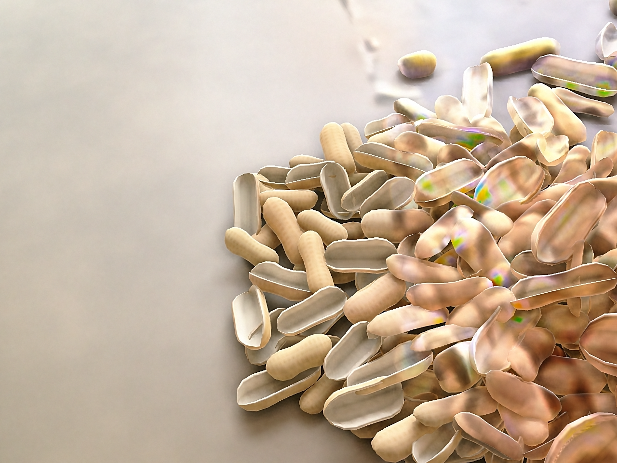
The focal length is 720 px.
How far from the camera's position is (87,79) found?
37.2 centimetres

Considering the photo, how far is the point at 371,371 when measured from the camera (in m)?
0.240

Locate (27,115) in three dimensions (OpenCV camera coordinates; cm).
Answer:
(-13.8, -5.7, 35.5)

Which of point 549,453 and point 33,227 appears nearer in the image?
point 549,453

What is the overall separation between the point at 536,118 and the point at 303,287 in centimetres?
13.1

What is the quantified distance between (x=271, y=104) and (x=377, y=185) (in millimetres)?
85

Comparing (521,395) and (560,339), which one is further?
(560,339)

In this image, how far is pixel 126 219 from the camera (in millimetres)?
310

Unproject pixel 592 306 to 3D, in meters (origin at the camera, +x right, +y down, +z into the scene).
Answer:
(0.094, 0.025, 0.240)

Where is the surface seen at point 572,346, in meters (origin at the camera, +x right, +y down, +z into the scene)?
(0.089, 0.039, 0.242)

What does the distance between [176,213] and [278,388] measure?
96 mm

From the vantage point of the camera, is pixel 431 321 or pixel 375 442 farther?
pixel 431 321

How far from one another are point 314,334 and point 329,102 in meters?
0.143

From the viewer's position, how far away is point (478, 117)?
1.057 feet

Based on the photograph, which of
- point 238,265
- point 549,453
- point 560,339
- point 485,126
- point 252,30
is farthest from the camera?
point 252,30

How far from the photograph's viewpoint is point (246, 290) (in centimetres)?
28.4

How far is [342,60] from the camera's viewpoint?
0.373 meters

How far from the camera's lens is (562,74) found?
0.354 meters

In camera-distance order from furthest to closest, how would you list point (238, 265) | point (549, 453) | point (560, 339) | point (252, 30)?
point (252, 30), point (238, 265), point (560, 339), point (549, 453)

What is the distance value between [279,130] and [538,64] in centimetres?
13.3

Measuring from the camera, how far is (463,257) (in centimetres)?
25.5

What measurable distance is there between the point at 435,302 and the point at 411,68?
154 millimetres

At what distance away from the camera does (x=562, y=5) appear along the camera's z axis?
0.396m
